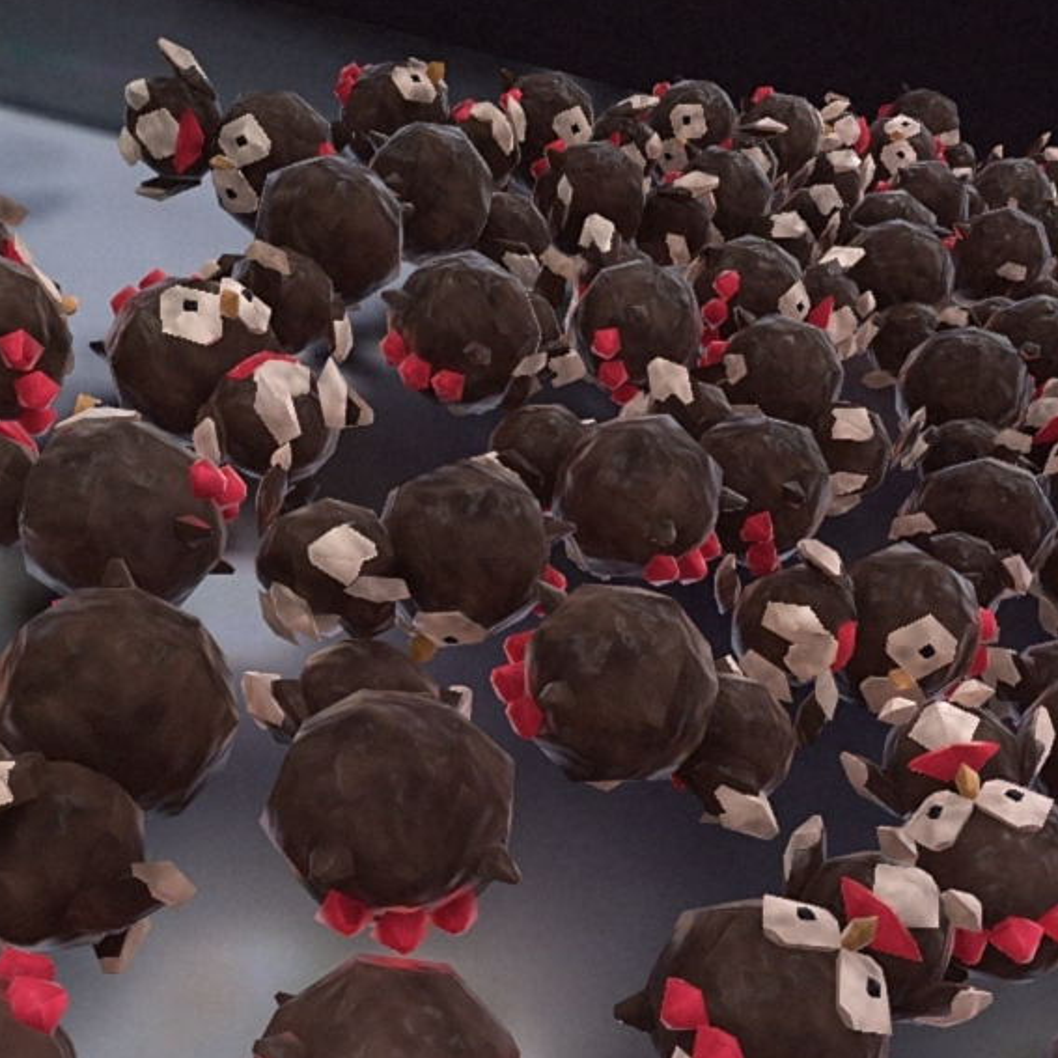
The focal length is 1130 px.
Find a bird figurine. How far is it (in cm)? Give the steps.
Position in the image: (94, 501)
Opposite edges: (43, 583), (67, 418)
Span in the image = √((67 - 43)² + (583 - 418)²) = 167 px
True span ≈ 1.8 cm
Depth = focal length × true span / span in the image = 1130 × 1.8 / 167 = 12.2 cm
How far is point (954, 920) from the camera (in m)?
0.111
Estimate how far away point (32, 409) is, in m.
0.136
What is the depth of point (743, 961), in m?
0.101
